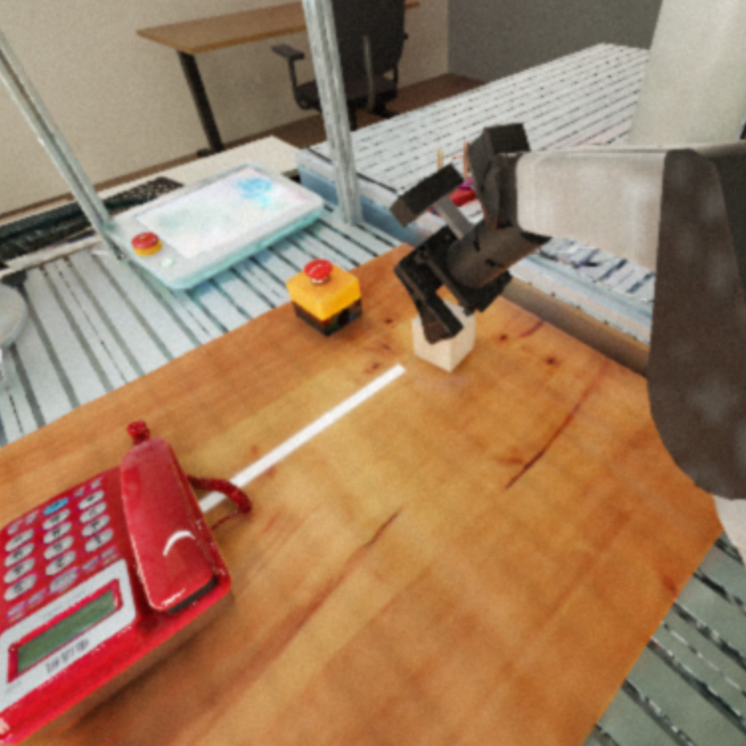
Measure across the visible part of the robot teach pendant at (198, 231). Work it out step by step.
Actual size ≈ 32.7 cm
Edges: (133, 259), (304, 188)
Size in the image = √((304 − 133)² + (259 − 188)²) = 185 px
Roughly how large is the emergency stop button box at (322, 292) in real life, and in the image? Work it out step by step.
Actual size ≈ 9.7 cm
Edges: (303, 270), (348, 321)
Size in the image = √((348 − 303)² + (321 − 270)²) = 68 px
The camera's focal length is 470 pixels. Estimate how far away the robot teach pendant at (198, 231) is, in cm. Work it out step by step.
Depth = focal length × actual size ÷ size in the image = 470 × 32.7 ÷ 185 = 83.1 cm
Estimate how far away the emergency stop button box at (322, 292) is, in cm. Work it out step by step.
Depth = focal length × actual size ÷ size in the image = 470 × 9.7 ÷ 68 = 67.0 cm
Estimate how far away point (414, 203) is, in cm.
46.5
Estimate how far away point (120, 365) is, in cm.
64.2
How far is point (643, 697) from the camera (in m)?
0.360
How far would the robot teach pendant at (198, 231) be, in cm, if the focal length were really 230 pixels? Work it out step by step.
Depth = focal length × actual size ÷ size in the image = 230 × 32.7 ÷ 185 = 40.7 cm
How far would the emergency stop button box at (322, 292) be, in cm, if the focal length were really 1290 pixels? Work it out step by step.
Depth = focal length × actual size ÷ size in the image = 1290 × 9.7 ÷ 68 = 184.0 cm
